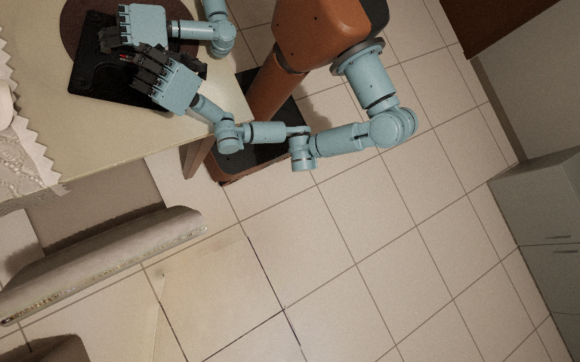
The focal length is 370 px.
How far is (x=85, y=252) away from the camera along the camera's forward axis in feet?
2.694

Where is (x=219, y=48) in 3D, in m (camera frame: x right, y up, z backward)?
(-0.207, 0.389, -1.070)

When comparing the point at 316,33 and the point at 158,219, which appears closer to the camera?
the point at 158,219

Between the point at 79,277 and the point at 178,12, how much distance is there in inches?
33.82

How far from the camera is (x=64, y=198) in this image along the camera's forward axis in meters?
1.262

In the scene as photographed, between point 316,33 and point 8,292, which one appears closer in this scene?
point 8,292

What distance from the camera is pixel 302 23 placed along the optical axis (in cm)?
100.3

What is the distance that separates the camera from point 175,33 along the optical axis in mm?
984

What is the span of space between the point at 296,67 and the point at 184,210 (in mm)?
555

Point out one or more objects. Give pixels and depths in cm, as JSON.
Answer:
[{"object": "lace table runner", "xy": [24, 161], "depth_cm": 93.8}]

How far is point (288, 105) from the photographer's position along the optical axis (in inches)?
74.45

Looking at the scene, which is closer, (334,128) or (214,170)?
(334,128)

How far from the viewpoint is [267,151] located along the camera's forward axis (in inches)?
70.73

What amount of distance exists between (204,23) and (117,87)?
1.031 ft

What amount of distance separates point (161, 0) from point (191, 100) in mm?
490

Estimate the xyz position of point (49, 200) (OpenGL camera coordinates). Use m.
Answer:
(-0.686, -0.057, -1.041)

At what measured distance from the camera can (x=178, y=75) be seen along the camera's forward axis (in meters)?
0.836

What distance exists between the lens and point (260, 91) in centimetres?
143.7
